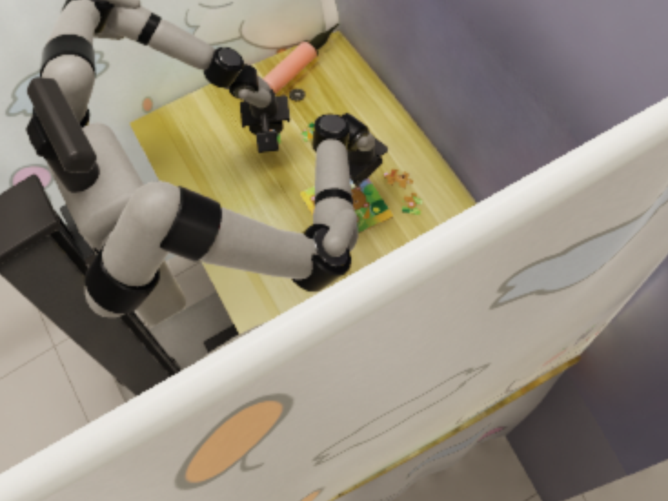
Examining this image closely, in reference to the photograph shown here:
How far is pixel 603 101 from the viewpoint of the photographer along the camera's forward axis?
2.968ft

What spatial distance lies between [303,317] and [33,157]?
1383mm

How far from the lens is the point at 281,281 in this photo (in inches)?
54.79

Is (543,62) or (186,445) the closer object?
(186,445)

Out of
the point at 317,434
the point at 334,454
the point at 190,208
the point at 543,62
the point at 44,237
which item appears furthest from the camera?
the point at 543,62

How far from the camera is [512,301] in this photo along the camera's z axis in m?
0.582

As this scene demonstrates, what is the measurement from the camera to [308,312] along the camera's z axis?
32.0 centimetres

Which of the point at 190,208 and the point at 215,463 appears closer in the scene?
the point at 215,463

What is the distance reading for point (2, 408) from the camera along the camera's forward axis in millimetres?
2025

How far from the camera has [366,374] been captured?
490mm

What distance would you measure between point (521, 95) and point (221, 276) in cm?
70.0

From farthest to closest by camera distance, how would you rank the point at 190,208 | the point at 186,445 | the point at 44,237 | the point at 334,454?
the point at 44,237
the point at 190,208
the point at 334,454
the point at 186,445

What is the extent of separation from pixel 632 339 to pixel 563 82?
0.445m

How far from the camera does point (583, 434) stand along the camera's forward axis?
143.0 centimetres

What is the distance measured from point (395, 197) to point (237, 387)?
119.0 cm

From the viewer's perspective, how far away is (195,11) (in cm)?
142.4

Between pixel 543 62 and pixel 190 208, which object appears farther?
pixel 543 62

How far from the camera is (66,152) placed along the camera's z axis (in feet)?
2.632

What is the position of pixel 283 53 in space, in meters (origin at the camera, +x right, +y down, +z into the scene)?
(-0.119, -0.498, 1.677)

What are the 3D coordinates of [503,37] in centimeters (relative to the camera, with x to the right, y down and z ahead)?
(27.9, -34.9, 106.1)

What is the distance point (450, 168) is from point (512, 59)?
45.8 cm

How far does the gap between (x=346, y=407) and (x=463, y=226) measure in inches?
11.17

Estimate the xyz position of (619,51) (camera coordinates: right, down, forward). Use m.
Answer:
(0.375, -0.265, 0.822)
